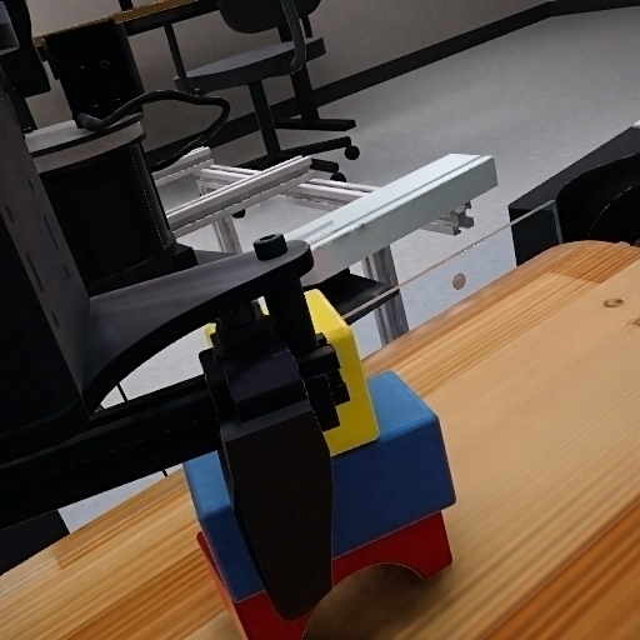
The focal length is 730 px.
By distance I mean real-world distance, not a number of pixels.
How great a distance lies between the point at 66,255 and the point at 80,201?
271 millimetres

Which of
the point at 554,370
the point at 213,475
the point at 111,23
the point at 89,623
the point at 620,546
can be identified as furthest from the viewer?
the point at 111,23

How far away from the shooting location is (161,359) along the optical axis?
5.509 ft

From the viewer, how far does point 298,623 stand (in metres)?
0.187

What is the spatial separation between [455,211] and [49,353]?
452 millimetres

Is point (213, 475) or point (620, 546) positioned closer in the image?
point (213, 475)

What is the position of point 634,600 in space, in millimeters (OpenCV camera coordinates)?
(78, 70, 182)

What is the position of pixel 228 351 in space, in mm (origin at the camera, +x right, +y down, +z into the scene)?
(-15, 5, 121)

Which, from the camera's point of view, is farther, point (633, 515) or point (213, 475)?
point (633, 515)

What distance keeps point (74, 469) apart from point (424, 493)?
90 mm

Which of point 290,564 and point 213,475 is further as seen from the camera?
point 213,475

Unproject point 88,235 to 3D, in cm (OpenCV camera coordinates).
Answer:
(-11.9, -4.3, 37.4)

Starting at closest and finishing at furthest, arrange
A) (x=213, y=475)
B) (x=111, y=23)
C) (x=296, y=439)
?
(x=296, y=439)
(x=213, y=475)
(x=111, y=23)

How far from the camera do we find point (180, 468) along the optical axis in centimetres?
28.6

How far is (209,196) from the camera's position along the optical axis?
2.049 feet

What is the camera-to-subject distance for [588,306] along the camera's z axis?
31.6 centimetres

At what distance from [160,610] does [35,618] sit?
4.4cm

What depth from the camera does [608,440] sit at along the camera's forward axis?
0.237m

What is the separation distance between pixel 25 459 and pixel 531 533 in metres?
0.149

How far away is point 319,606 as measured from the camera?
0.206 meters

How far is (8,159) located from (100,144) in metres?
0.287

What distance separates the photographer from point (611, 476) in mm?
222

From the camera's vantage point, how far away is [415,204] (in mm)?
446
